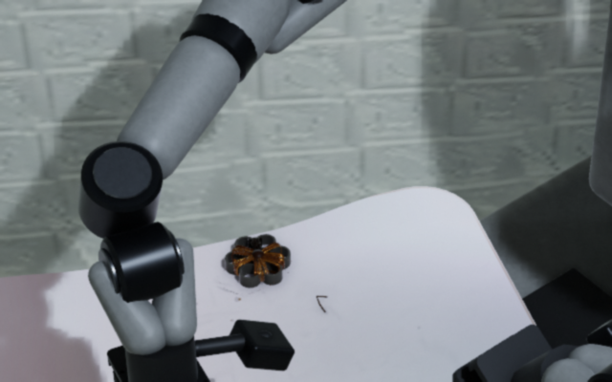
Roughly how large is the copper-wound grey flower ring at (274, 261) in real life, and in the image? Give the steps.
Real span ≈ 6.5 cm
Edge pixels: (224, 264), (290, 257)
Apparent span = √((290 - 224)² + (264 - 257)²) = 66 px
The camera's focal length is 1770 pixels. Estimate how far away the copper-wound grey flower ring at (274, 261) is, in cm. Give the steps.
Depth = focal length · real span / apparent span = 1770 · 6.5 / 66 = 174.3 cm
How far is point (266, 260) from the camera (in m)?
1.747
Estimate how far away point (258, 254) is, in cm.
175.2
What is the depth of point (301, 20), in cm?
151.3
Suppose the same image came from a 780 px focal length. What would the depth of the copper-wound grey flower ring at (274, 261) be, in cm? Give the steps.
Depth = focal length · real span / apparent span = 780 · 6.5 / 66 = 76.8 cm
